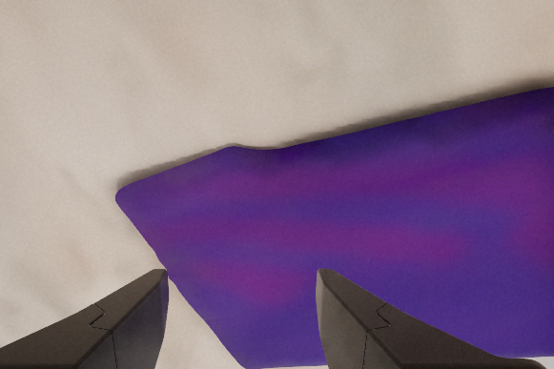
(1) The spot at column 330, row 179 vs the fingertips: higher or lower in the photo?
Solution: higher
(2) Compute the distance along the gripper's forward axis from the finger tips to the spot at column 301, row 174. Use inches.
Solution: 5.8 inches
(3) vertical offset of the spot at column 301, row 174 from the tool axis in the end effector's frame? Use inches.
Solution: down by 1.5 inches
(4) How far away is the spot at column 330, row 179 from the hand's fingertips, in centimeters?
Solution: 15.3 centimeters
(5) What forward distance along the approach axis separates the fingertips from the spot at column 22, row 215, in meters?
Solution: 0.209 meters
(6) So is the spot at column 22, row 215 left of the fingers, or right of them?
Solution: left
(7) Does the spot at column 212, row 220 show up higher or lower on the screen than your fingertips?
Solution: higher
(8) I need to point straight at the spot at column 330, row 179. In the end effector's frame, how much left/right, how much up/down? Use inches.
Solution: right by 1.7 inches; down by 1.5 inches
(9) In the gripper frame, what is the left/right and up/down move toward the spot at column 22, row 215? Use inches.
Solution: left by 5.6 inches; down by 3.8 inches
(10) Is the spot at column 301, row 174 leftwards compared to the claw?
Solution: no
